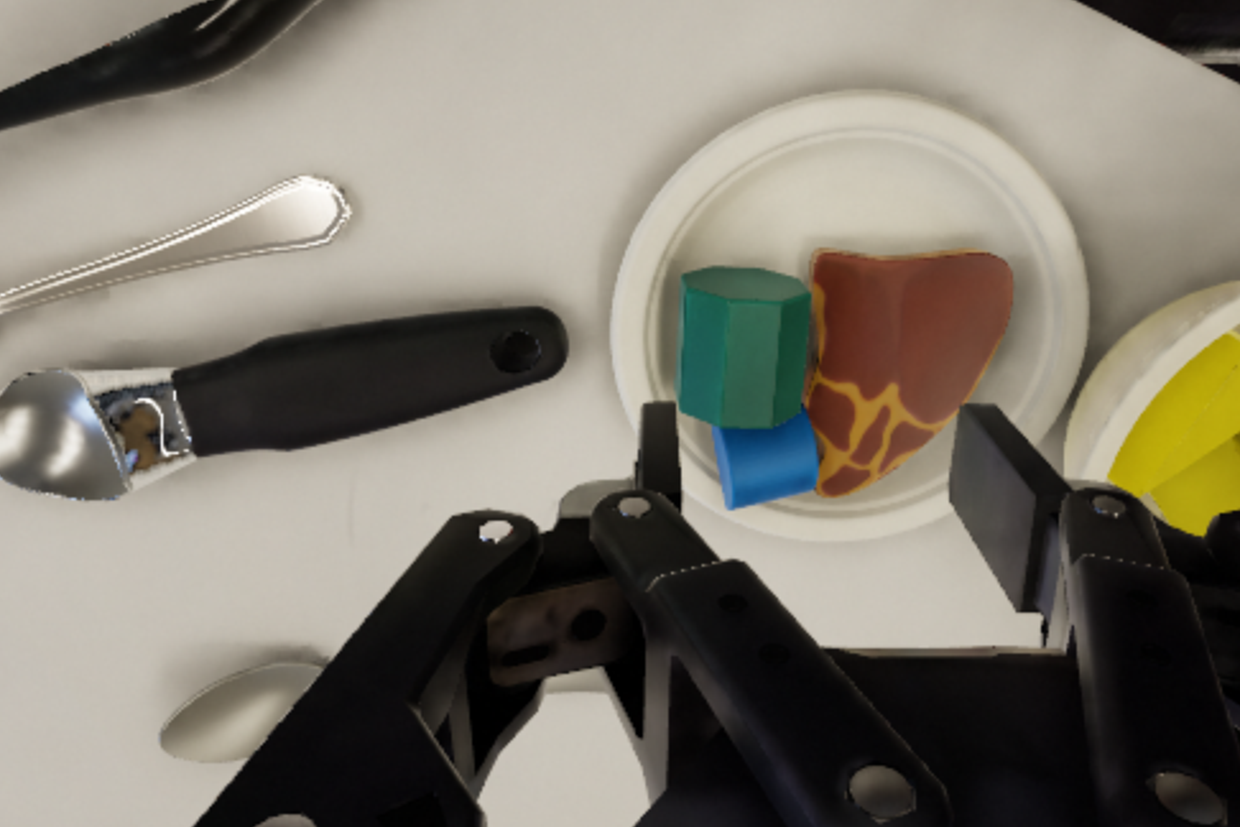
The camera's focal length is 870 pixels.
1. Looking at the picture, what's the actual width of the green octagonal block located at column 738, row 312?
39 mm
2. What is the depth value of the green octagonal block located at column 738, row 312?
245 mm
